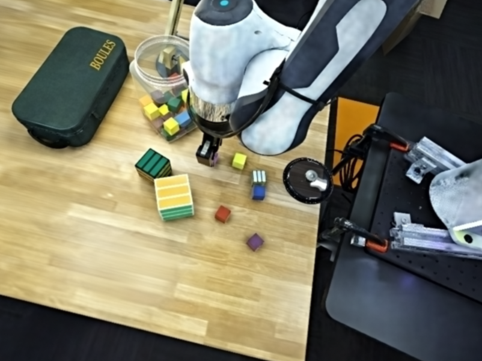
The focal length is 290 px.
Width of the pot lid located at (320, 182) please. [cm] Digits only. 12.3
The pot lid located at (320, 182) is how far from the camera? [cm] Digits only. 67.8
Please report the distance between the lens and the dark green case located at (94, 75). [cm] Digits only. 67.7
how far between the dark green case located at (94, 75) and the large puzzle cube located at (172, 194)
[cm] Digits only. 35.9
